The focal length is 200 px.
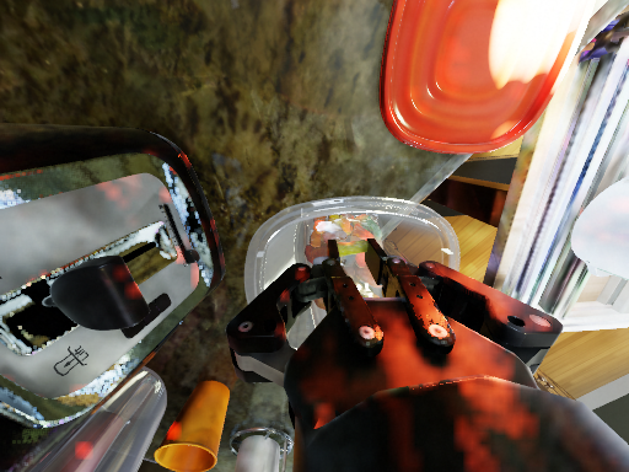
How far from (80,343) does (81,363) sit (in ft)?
0.033

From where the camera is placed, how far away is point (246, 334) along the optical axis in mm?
75

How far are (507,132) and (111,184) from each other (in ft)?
1.086

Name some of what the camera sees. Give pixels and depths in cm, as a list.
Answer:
- orange cup [183, 452]: 29.2 cm

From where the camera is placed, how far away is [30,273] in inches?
3.45

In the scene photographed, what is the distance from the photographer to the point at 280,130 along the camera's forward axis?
0.192 m

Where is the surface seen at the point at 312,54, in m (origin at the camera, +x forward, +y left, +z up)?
(0.170, 0.002, 0.155)

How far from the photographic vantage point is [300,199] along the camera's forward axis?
0.716 ft

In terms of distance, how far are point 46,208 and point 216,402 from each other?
1.134 feet

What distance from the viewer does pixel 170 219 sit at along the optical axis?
0.165 meters

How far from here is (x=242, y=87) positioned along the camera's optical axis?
17.8cm

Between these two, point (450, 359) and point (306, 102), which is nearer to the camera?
point (450, 359)

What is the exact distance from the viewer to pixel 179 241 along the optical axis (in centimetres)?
17.3

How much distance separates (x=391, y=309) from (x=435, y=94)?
0.200 m

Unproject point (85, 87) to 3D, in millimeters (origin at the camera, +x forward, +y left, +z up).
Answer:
(176, 203, 131)

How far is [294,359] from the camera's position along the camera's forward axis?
0.069 m

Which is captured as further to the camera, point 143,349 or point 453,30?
point 453,30

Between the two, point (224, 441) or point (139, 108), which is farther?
point (224, 441)
